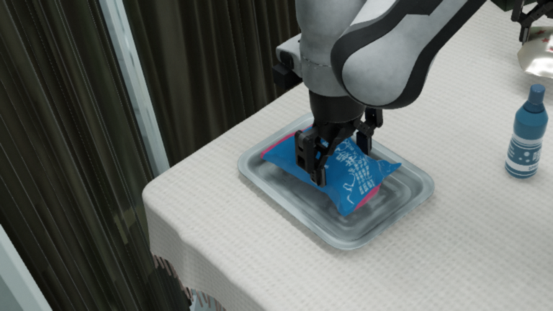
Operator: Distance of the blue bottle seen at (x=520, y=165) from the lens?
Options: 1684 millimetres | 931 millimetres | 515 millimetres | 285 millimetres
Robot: 931 millimetres
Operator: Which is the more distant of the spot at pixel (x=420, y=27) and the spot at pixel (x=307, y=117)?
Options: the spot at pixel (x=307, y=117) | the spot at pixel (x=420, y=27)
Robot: the spot at pixel (x=307, y=117)
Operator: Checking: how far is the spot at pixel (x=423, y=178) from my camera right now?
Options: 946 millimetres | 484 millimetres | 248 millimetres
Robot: 946 millimetres
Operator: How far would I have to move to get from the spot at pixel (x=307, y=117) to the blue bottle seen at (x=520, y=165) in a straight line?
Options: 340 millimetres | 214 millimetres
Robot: 340 millimetres
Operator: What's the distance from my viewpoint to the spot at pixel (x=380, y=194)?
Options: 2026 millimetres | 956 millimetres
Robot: 956 millimetres
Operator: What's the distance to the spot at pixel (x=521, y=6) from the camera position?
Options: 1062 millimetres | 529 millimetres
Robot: 1062 millimetres
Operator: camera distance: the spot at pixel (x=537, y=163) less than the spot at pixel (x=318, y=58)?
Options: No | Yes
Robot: No
